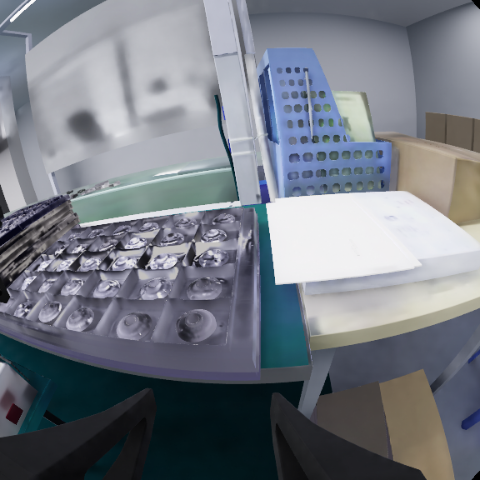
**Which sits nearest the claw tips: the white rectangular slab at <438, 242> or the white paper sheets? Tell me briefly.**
The nearer one: the white paper sheets.

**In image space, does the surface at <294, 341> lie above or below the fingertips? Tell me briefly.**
In the image, the surface at <294, 341> is above the fingertips.

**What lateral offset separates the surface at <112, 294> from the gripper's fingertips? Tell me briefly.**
About 0.135 m to the left, I think.

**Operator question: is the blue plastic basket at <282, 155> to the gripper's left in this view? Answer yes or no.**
No

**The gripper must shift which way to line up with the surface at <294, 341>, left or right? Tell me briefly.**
It's right for the surface at <294, 341>.

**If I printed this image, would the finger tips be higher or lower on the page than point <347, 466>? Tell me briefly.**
The finger tips are higher in the image.

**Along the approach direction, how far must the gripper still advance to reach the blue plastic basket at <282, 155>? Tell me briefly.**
0.342 m.

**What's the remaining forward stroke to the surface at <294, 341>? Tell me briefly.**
Still 0.108 m.

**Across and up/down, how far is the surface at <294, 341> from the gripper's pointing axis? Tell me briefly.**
It's 0.068 m to the right and 0.030 m down.

